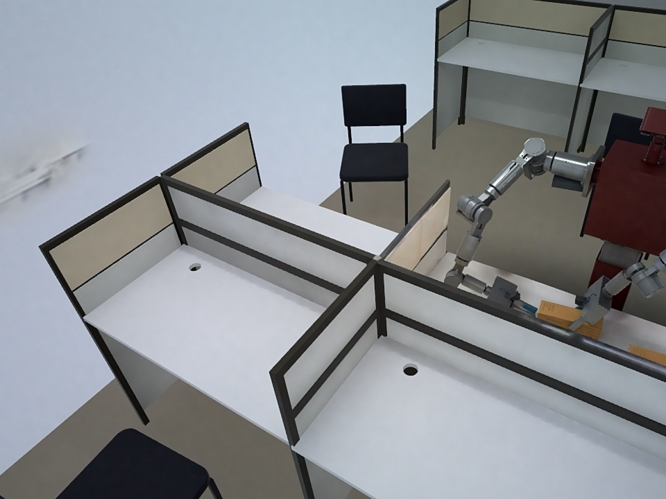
Question: Checking: how far is the spot at pixel (636, 346) from my camera right now? Roughly is fine.
Answer: 1.6 m

Question: Camera distance of the spot at pixel (540, 306)? Roughly is fine.
Answer: 1.8 m

Question: Estimate the camera's range to the spot at pixel (546, 317). Roughly is fine.
Answer: 1.8 m

Question: How far back from the lens is the spot at pixel (624, 150)? Roughly is fine.
Answer: 1.7 m

Question: Please estimate how far the spot at pixel (636, 346) lies from the spot at pixel (540, 306). Roughly is fine.
Answer: 0.3 m

